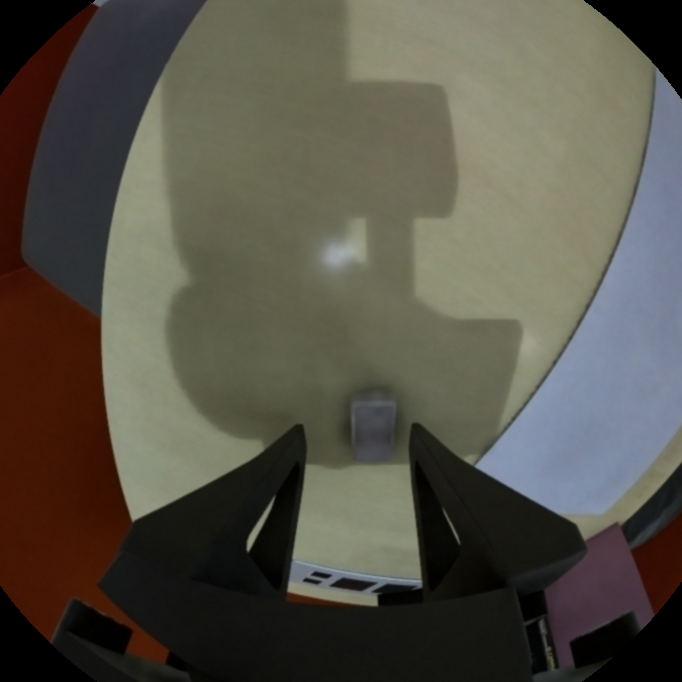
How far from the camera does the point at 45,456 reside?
0.208 m

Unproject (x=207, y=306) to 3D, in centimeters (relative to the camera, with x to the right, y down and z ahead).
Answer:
(-5.1, -1.3, 10.1)

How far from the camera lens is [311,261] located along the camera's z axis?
0.093 metres

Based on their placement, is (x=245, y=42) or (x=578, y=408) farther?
(x=578, y=408)

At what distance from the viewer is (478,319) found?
97mm

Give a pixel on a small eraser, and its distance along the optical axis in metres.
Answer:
(381, 423), 0.106 metres

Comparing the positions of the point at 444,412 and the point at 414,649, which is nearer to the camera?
the point at 414,649

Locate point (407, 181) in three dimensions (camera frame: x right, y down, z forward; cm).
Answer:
(2.1, -5.0, 8.0)

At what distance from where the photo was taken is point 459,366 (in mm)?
106

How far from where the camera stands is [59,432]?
24.5cm

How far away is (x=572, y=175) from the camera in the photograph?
0.071m

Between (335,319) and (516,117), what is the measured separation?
0.329 feet

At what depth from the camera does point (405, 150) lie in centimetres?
7.6

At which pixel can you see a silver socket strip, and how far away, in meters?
[317, 572], 0.193 meters

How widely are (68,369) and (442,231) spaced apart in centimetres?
55.5

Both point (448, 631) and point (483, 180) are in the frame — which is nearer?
point (448, 631)

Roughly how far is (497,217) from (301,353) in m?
0.086

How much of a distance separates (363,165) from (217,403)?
112mm

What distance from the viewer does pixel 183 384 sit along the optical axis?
0.118 m
